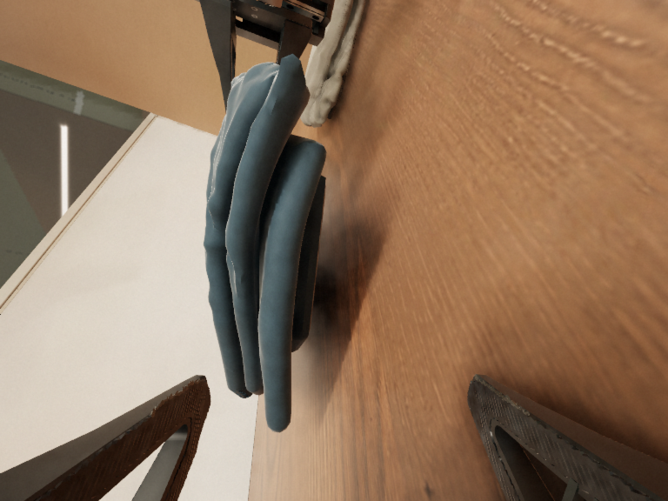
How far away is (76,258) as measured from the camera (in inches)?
17.10

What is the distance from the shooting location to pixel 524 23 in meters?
0.118

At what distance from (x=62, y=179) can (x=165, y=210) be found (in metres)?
0.213

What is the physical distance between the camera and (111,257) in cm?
46.0

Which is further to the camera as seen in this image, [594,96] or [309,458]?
[309,458]

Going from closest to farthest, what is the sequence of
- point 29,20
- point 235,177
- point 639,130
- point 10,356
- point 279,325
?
point 639,130 → point 235,177 → point 279,325 → point 10,356 → point 29,20

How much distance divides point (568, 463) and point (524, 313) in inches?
1.89

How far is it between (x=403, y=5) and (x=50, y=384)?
0.610 metres

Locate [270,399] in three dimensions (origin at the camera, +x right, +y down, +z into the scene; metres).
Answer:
(-0.040, 0.094, 0.161)

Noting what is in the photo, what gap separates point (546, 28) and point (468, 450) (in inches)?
6.90

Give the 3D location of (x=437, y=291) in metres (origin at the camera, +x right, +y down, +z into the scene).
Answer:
(0.053, 0.021, 0.129)

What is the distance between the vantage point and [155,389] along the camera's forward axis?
1.238 ft

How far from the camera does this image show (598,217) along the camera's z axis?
7.8 cm

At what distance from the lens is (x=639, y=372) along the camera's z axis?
6.4 centimetres

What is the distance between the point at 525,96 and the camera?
109 millimetres

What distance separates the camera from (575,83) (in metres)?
0.093

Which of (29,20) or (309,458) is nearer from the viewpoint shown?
(309,458)
